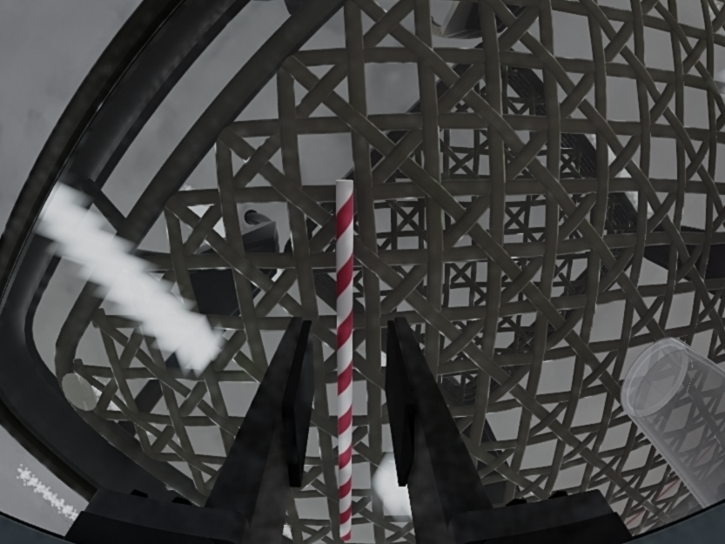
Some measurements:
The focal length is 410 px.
Q1. Could you estimate how far the spot at (446, 485) is from the camera?
A1. Looks like 6.5 cm.

Q2. Tell me if the spot at (395, 388) is beyond 20 cm from the camera. (Y/N)
A2. N.

Q3. closer to camera: the spot at (22, 198) or the spot at (279, 535)?
A3. That would be the spot at (279, 535).

Q4. Could you estimate how far the spot at (98, 67) is from the camera?
A4. That's 13.2 cm.

Q5. depth of the spot at (346, 194)
A5. 15.3 cm, roughly.

